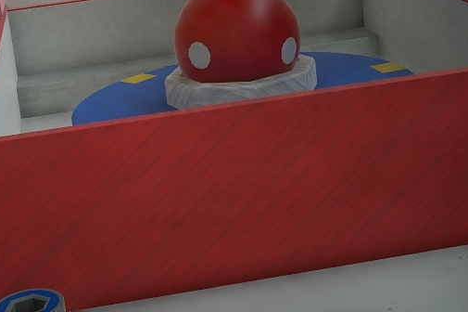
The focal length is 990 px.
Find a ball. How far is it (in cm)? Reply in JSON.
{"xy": [237, 38], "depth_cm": 47.1}
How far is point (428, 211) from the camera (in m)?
0.37
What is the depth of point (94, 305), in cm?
36.4
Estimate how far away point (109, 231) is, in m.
0.36
